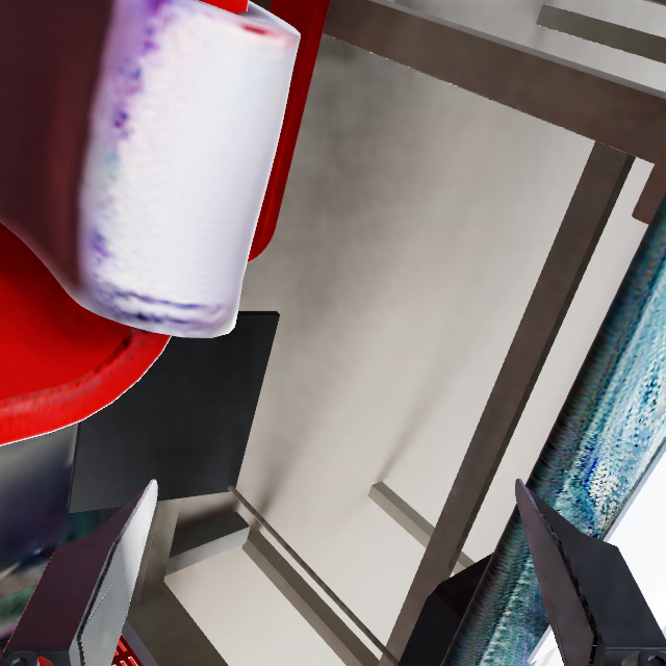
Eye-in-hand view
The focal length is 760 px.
Input: Seen from the camera, which is farther off, the spot at (600, 583) or the spot at (125, 490)?
Output: the spot at (125, 490)
Input: How far from the camera would you say the spot at (574, 540) is, in inches?
Output: 6.0 inches
Input: For the spot at (206, 640) and the spot at (271, 119), how much farther from the camera is the first, in inches?
Output: 34.8 inches
Input: how far away is the spot at (234, 369) from the camera in this shot
(in inches)
Output: 39.5 inches
Input: Is the spot at (95, 281) at less than 8.1 inches from the camera? Answer yes or no.
Output: no
Input: Estimate the real-world distance between the spot at (125, 490) and the spot at (574, 540). (in inches)
Output: 37.2 inches
Input: How far is the spot at (600, 583) away from the spot at (95, 281), in inches?
Output: 8.6 inches
